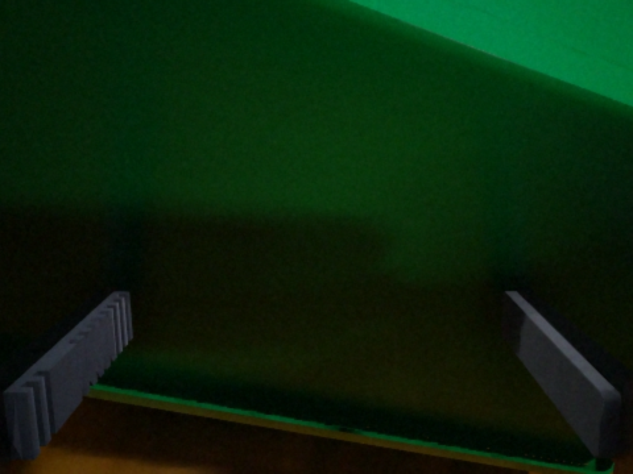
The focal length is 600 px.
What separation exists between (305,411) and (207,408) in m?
0.033

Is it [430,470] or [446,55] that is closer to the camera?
[446,55]

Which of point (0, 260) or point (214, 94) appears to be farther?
point (0, 260)

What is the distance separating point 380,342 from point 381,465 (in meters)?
0.093

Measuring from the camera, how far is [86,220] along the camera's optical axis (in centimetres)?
13.3

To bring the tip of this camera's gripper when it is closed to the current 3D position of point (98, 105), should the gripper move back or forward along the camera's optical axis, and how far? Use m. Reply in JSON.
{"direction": "back", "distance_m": 0.038}

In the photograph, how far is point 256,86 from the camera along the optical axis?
108 mm

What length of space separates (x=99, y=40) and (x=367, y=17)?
0.045m

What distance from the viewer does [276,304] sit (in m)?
0.154

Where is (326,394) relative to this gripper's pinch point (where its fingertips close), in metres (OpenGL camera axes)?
(0.003, -0.030, -0.038)

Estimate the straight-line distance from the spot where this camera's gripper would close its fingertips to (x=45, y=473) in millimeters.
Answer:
114

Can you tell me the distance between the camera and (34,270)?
0.476 feet

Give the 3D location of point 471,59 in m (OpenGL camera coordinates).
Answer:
(0.027, 0.031, -0.104)

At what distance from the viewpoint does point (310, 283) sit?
0.486ft

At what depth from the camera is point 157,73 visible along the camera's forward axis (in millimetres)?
106

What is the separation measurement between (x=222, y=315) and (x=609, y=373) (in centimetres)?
9.3

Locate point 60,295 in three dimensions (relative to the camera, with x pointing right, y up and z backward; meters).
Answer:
(-0.065, -0.015, -0.152)

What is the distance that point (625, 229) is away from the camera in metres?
0.134

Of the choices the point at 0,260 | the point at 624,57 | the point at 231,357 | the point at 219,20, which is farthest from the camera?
the point at 231,357

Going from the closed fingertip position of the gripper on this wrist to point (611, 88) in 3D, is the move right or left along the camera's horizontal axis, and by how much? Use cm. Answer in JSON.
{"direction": "right", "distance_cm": 5.5}

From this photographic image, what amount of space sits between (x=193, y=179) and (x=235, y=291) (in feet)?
0.121

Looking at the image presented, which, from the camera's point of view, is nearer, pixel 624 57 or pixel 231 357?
pixel 624 57

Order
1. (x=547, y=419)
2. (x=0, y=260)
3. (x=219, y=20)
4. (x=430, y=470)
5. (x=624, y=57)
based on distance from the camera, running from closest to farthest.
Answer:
(x=219, y=20) → (x=624, y=57) → (x=0, y=260) → (x=547, y=419) → (x=430, y=470)

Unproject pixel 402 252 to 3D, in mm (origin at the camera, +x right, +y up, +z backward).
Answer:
(20, -4, -140)

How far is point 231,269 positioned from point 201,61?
2.17 inches

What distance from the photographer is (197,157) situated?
12.0 centimetres

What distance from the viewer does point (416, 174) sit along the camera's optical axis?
0.123m
